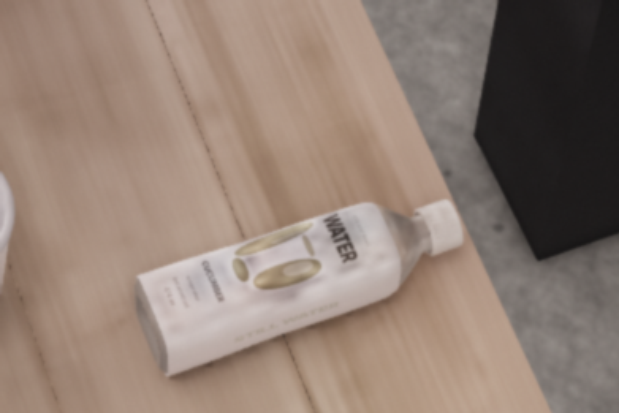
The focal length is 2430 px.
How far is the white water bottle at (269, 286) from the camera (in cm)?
159.3
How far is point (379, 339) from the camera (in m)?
1.61
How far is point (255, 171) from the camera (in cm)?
166.6
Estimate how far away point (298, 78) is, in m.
1.70
